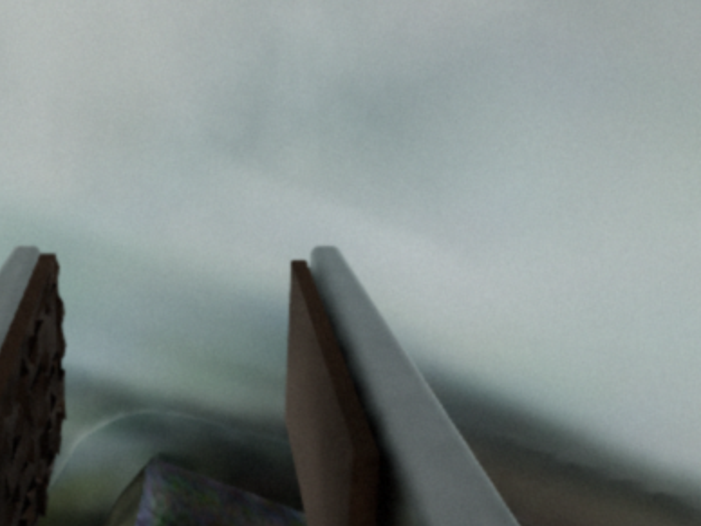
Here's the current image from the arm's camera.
Q1. Depth of point x=401, y=413 from the viewer? Reply in plain English.
A1. Roughly 3.2 inches.

Q2. How far away from the viewer does point x=364, y=474 sit? Reply in plain English.
A2. Point x=364, y=474 sits about 3.1 inches away.

Q3. Range to point x=22, y=297? Reply in plain English.
A3. Somewhere near 3.9 inches.

Q4. how far away is point x=373, y=505 from the camera in this shot
Reply in plain English.
A4. That's 3.1 inches.

Q5. How far is point x=291, y=465 from me, looking through this camera? Reply in plain English.
A5. I'd estimate 7.3 inches.

Q6. Is point x=215, y=494 at a shallower depth than point x=302, y=391? Yes or no?
A6. No

Q7. I'd like to know the distance between point x=401, y=413 and point x=364, y=474. Reply in plain English.
A7. ~0.3 inches

